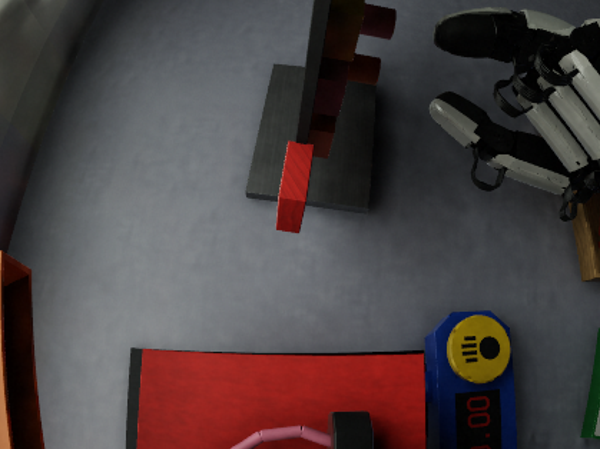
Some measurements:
Prompt: camera to the spot at pixel <186, 33> distance pls
(Unit: centimetres) Answer in JSON.
Response: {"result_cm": 35.0}

Prompt: Is the spot at pixel <393, 210> or is the spot at pixel <434, 426> the farther one from the camera? Answer in JSON.
Response: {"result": "spot at pixel <393, 210>"}

Prompt: Camera-to-spot at pixel <242, 396> range? (Unit: centimetres) Answer in JSON.
Response: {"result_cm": 14.5}

Prompt: depth from camera for the spot at pixel <444, 89>
(Unit: centimetres) Answer in JSON.
Response: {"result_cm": 33.1}

Prompt: Would the spot at pixel <110, 398> be farther from the viewpoint than the spot at pixel <238, 132>? Answer in JSON.
Response: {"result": false}

Prompt: Taking depth into account, what's the distance between the spot at pixel <434, 426> and the spot at pixel <242, 396>? (Unit: centimetres) Answer in JSON.
Response: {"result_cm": 13.3}

